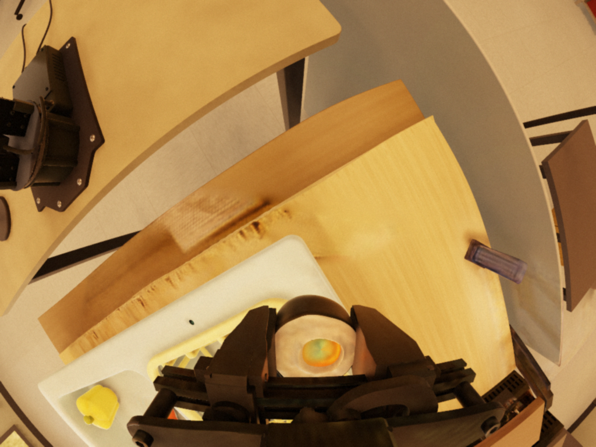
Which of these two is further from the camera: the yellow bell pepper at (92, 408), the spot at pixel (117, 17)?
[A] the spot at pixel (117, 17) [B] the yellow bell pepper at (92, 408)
A
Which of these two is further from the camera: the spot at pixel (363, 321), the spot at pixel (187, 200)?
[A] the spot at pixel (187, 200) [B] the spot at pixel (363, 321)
A
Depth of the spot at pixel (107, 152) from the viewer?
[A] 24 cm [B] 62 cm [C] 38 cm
A
